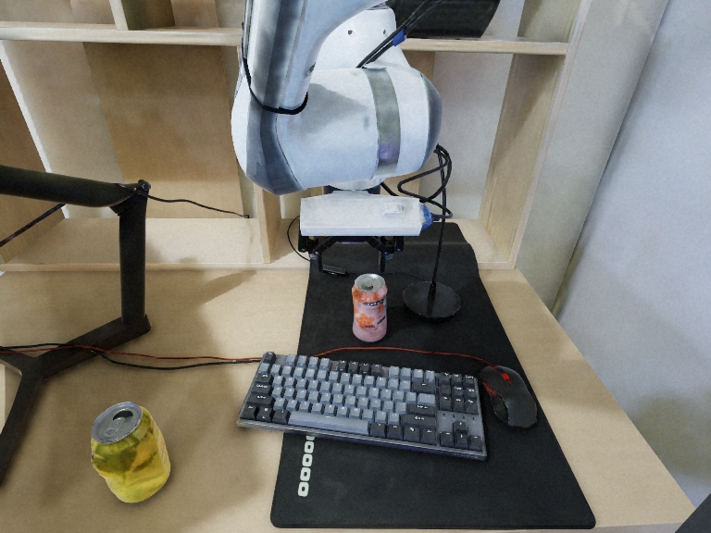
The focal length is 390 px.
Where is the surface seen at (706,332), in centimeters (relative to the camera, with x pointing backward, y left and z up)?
(-84.2, -75.1, -14.1)

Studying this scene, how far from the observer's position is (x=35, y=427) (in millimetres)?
578

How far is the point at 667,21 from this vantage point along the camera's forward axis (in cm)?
92.9

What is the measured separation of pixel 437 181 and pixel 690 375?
2.467 feet

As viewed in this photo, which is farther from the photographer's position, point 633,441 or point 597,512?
point 633,441

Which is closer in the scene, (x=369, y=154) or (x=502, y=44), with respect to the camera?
(x=369, y=154)

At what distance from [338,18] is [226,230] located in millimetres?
935

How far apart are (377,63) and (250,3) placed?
13.5 cm

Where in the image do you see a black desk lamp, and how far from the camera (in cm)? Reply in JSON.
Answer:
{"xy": [442, 303], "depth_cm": 81.5}

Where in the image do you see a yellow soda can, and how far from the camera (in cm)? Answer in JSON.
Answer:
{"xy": [121, 431], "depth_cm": 44.8}

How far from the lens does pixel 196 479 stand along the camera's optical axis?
0.521 m

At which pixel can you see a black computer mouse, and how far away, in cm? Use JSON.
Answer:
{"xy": [511, 390], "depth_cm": 60.9}

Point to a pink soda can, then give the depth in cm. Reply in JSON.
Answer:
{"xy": [375, 289], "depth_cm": 68.9}

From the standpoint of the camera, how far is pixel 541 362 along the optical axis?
2.351 ft

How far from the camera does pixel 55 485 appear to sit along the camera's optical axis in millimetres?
509

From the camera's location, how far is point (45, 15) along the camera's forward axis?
880 millimetres

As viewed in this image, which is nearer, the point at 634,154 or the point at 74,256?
the point at 74,256

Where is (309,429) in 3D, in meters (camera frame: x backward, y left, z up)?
(-0.565, 0.066, -0.234)

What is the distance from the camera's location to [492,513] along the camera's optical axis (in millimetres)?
493

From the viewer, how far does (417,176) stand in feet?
1.519

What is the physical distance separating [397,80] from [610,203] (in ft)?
3.466
